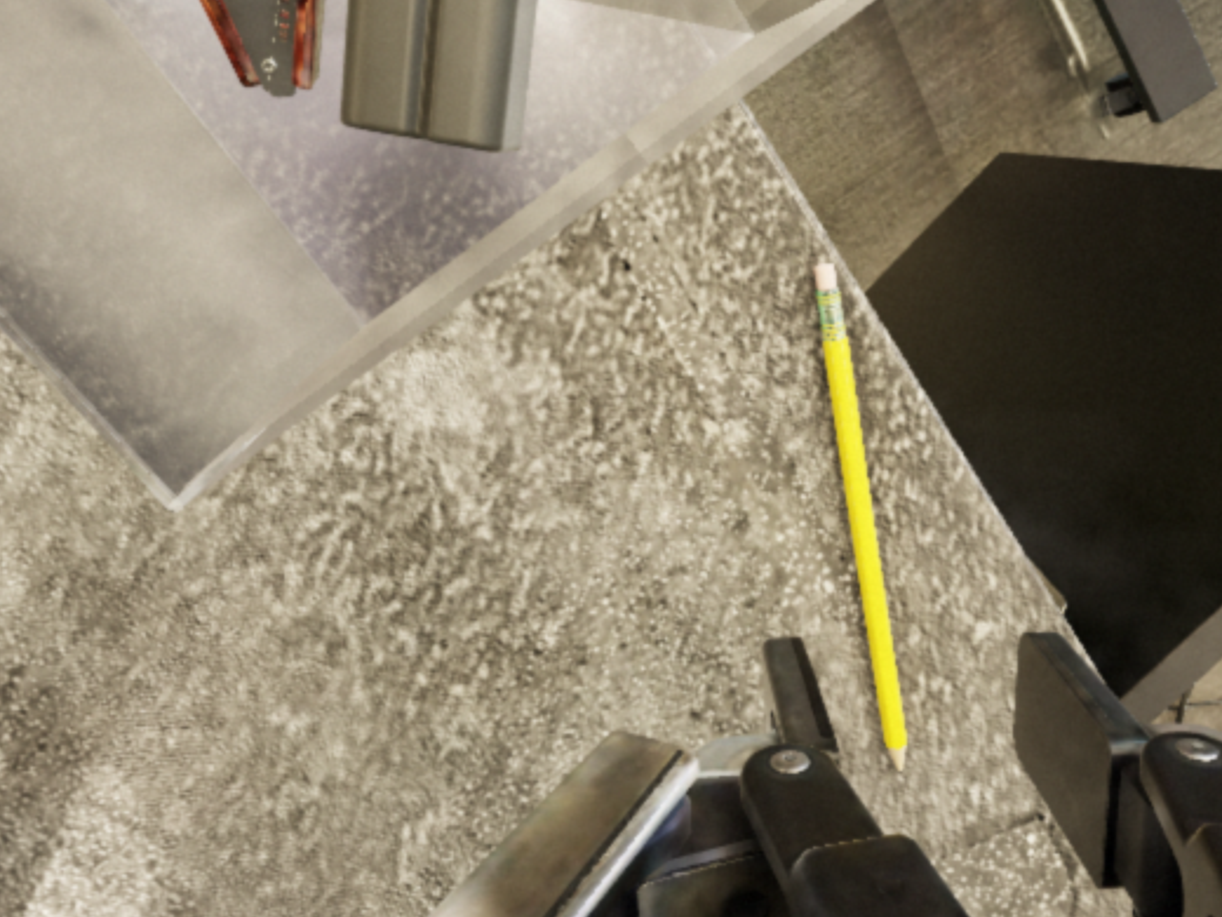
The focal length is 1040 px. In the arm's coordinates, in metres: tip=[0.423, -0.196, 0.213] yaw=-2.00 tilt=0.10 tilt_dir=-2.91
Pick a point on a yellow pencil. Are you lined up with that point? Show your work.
Yellow pencil: pixel (840, 344)
Spot straight below the gripper: (762, 402)
Gap right in the picture: about 0.024 m
Gap up in the picture: about 0.020 m
Picture right, in the arm's axes = (cos(yaw), sin(yaw)) = (cos(-2.00), sin(-2.00)) = (-0.416, -0.909)
Picture up, in the arm's axes = (-sin(yaw), cos(yaw)) = (0.909, -0.416)
Move = gap right * picture right + gap up * picture up = 0.024 * (-0.416, -0.909) + 0.020 * (0.909, -0.416) = (0.008, -0.030) m
Goal = tip + move = (0.423, -0.196) + (0.008, -0.030) = (0.431, -0.226) m
Length of the move = sqrt(0.008^2 + (-0.030)^2) = 0.031 m
Lined up (within 0.02 m)? 0.031 >= 0.02, so no
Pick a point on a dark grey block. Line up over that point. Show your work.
Dark grey block: pixel (433, 19)
Spot straight below the gripper: (762, 402)
Gap right in the picture: about -0.084 m
Gap up in the picture: about 0.112 m
Picture right, in the arm's axes = (cos(yaw), sin(yaw)) = (cos(-2.00), sin(-2.00)) = (-0.416, -0.909)
Picture up, in the arm's axes = (-sin(yaw), cos(yaw)) = (0.909, -0.416)
Move = gap right * picture right + gap up * picture up = -0.084 * (-0.416, -0.909) + 0.112 * (0.909, -0.416) = (0.137, 0.030) m
Goal = tip + move = (0.423, -0.196) + (0.137, 0.030) = (0.560, -0.166) m
Length of the move = sqrt(0.137^2 + 0.030^2) = 0.140 m
Lined up already (within 0.02 m)? 0.140 >= 0.02, so no
